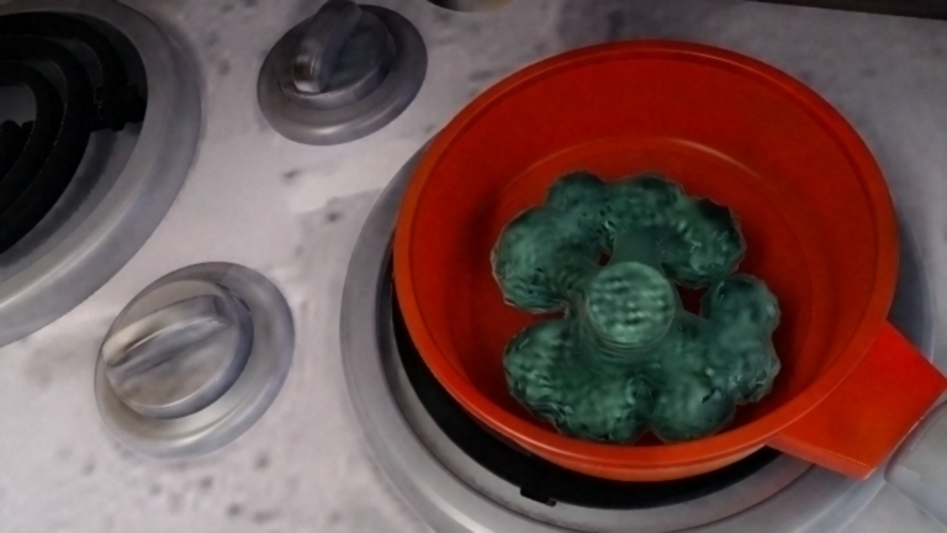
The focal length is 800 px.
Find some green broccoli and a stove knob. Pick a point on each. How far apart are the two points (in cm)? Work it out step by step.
Green broccoli: pixel (713, 359), depth ≈ 14.0 cm
Stove knob: pixel (176, 365), depth ≈ 19.4 cm
Gap across the image ≈ 11.5 cm
Depth gap = 19.4 − 14.0 = 5.4 cm
Straight-line distance = √(gap across the image² + depth gap²) = √(11.5² + 5.4²) = 12.7 cm
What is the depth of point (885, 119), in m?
0.202
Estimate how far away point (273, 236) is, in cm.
22.3
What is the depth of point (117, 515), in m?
0.191
